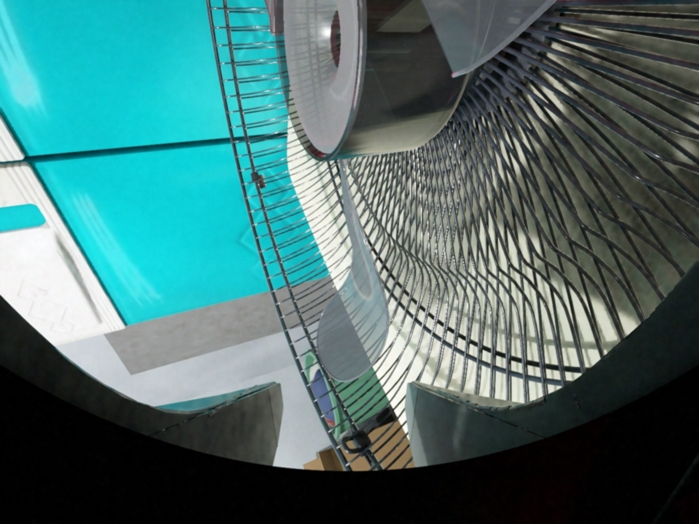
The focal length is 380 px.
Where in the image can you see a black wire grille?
(474, 73)

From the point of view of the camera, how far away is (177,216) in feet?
1.715

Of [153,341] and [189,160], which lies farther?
[153,341]

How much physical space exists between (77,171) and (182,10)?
0.213 m

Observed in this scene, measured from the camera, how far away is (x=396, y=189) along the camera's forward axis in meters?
0.201

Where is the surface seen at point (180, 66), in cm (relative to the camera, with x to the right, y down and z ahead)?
(-17.1, -19.8, 38.4)

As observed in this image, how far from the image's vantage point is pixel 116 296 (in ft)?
1.938

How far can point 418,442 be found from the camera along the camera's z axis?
10.4 centimetres

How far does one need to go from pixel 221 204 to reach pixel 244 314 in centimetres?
121.8

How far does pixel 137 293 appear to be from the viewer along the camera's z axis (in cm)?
60.5

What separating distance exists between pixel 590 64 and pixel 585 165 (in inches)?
1.01

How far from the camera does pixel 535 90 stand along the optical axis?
0.148 m

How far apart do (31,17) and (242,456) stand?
412 mm

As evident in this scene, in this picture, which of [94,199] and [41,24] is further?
[94,199]

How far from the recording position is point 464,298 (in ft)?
0.654

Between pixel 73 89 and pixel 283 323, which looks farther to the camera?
pixel 73 89

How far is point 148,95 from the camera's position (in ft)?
1.285

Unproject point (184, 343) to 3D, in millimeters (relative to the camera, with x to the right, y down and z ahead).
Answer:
(-727, 359, 1663)
